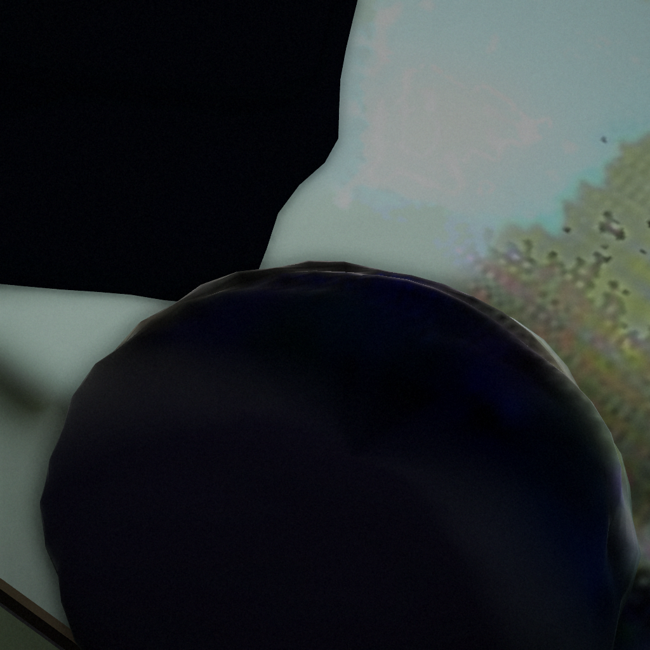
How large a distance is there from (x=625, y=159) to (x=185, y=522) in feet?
0.573

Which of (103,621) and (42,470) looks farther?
(42,470)

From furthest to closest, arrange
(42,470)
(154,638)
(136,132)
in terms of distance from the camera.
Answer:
(136,132) > (42,470) > (154,638)

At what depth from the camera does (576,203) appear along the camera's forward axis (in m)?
0.694

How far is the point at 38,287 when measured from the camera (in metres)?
0.670

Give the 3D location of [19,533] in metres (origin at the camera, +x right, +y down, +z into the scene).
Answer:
(-0.074, 0.051, 0.631)

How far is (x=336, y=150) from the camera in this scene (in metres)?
0.700

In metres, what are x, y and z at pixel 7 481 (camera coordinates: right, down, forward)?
(-0.078, 0.038, 0.639)

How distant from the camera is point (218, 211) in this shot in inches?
26.90

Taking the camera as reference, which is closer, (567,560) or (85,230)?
(567,560)

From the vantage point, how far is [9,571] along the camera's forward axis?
0.625m

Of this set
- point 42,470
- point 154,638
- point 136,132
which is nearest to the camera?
point 154,638

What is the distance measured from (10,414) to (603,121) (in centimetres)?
18.3

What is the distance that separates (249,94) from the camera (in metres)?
0.701

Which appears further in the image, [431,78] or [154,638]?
[431,78]

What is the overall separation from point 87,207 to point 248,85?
0.057m

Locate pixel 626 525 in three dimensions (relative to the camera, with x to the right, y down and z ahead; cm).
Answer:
(7.4, 4.9, 63.5)

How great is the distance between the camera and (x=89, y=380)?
0.639 m

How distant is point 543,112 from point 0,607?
20.5 centimetres

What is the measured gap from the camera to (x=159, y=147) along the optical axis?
0.694 meters

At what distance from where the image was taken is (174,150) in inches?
27.31

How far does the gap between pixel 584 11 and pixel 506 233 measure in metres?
0.081

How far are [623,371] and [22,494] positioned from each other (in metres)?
0.156
